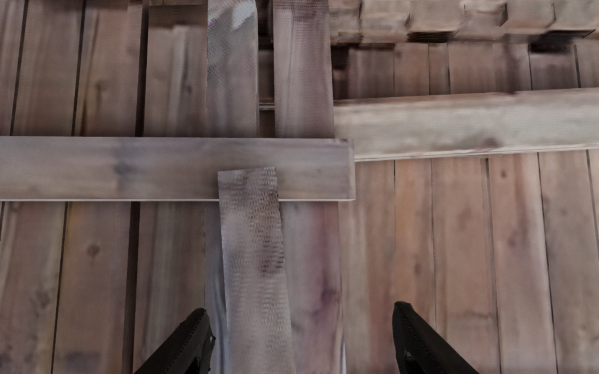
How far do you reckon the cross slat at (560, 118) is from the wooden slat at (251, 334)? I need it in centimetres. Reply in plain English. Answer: The 3D distance between the cross slat at (560, 118) and the wooden slat at (251, 334) comes to 35.5 centimetres.
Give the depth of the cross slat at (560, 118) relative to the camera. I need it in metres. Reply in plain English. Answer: Measured from the camera, the cross slat at (560, 118) is 0.268 metres away.
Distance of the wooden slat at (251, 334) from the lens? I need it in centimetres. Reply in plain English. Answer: The distance from the camera to the wooden slat at (251, 334) is 16.6 centimetres.
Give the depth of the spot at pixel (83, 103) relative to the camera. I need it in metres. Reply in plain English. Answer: The spot at pixel (83, 103) has a depth from the camera of 0.240 metres.
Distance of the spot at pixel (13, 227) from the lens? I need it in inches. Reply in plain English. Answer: Looking through the camera, the spot at pixel (13, 227) is about 8.8 inches away.
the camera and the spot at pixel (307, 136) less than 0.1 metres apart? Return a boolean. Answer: false
